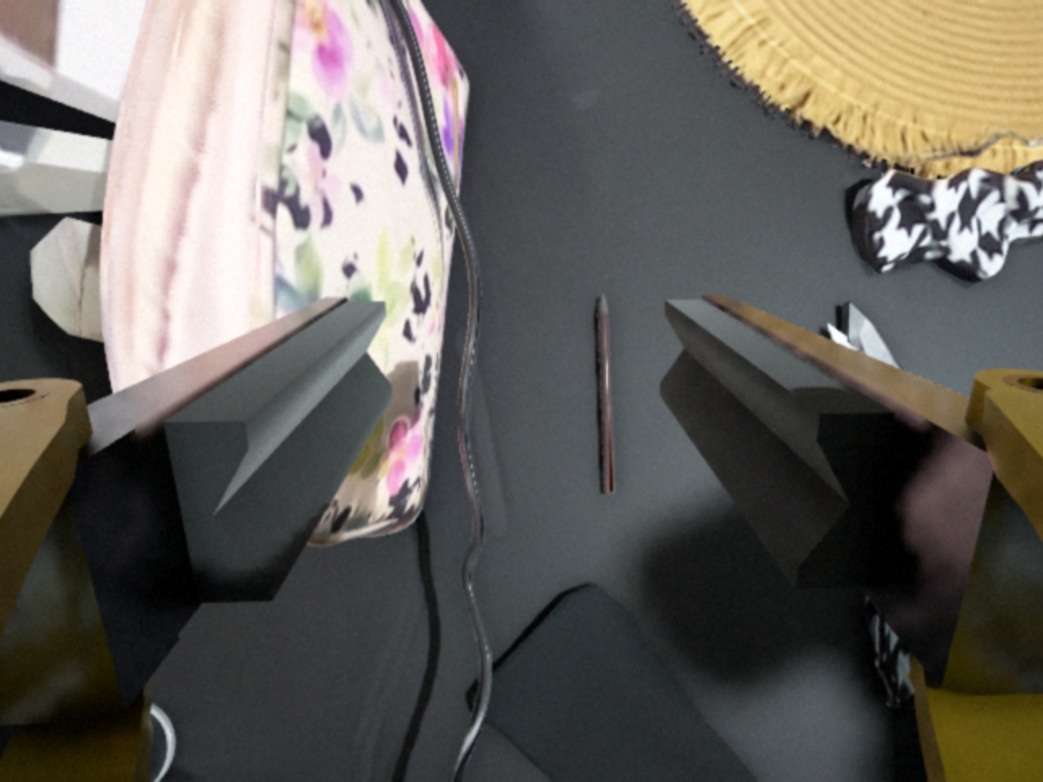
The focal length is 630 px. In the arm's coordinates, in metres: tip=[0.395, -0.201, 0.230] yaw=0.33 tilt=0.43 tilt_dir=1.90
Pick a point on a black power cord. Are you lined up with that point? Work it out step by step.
Black power cord: pixel (475, 328)
Spot straight below the gripper: (523, 411)
Offset right in the picture: about -0.019 m
Offset up in the picture: about 0.028 m
Picture right, in the arm's axes = (cos(yaw), sin(yaw)) = (cos(0.33), sin(0.33)) = (0.946, 0.324)
Picture up, in the arm's axes = (-sin(yaw), cos(yaw)) = (-0.324, 0.946)
Move = offset right * picture right + offset up * picture up = -0.019 * (0.946, 0.324) + 0.028 * (-0.324, 0.946) = (-0.027, 0.020) m
Goal = tip + move = (0.395, -0.201) + (-0.027, 0.020) = (0.368, -0.181) m
Length of the move = sqrt((-0.027)^2 + 0.020^2) = 0.034 m
Lined up (within 0.02 m)? 0.034 >= 0.02, so no
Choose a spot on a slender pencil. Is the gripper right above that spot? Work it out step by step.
Slender pencil: pixel (605, 349)
Spot straight below the gripper: (523, 411)
Offset right in the picture: about 0.038 m
Offset up in the picture: about 0.028 m
Picture right, in the arm's axes = (cos(yaw), sin(yaw)) = (cos(0.33), sin(0.33)) = (0.946, 0.324)
Picture up, in the arm's axes = (-sin(yaw), cos(yaw)) = (-0.324, 0.946)
Move = offset right * picture right + offset up * picture up = 0.038 * (0.946, 0.324) + 0.028 * (-0.324, 0.946) = (0.027, 0.039) m
Goal = tip + move = (0.395, -0.201) + (0.027, 0.039) = (0.422, -0.162) m
Length of the move = sqrt(0.027^2 + 0.039^2) = 0.047 m
Lined up (within 0.02 m)? 0.047 >= 0.02, so no
